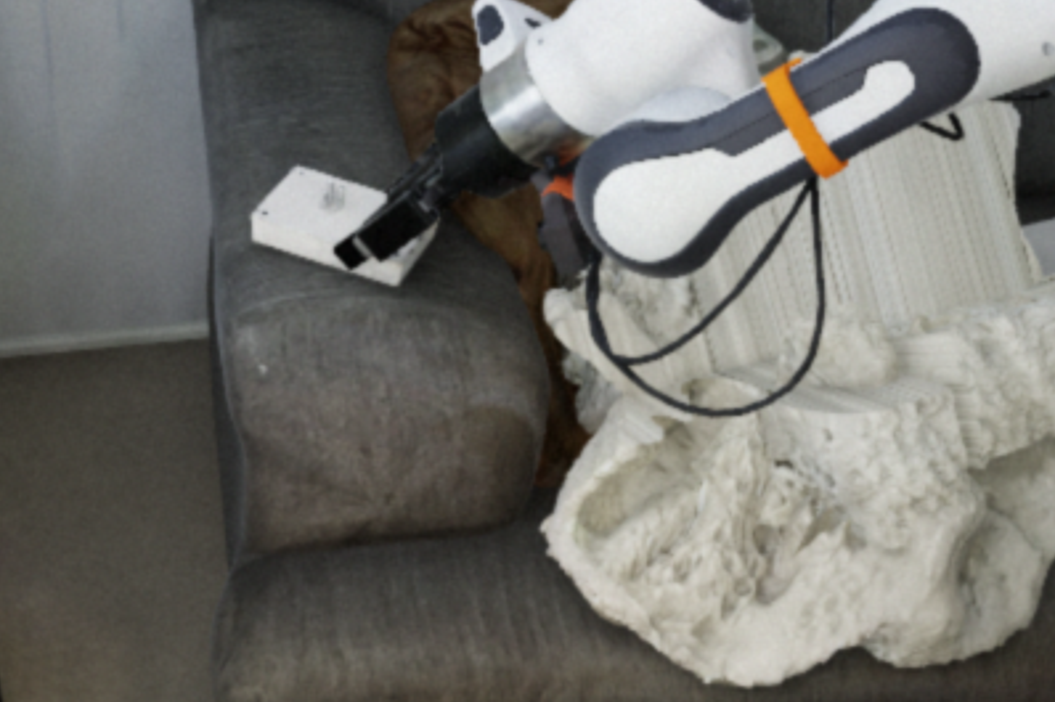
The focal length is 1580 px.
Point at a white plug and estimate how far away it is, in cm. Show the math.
Location: (300, 223)
Opposite edges: (302, 256), (329, 175)
Size in pixels = sqrt((329 - 302)^2 + (256 - 175)^2) = 85 px
Real size ≈ 6.6 cm
Depth = focal length * real size / size in pixels = 1580 * 6.6 / 85 = 122.7 cm
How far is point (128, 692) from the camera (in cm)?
162.6
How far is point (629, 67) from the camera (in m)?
1.006
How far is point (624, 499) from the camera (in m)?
1.254
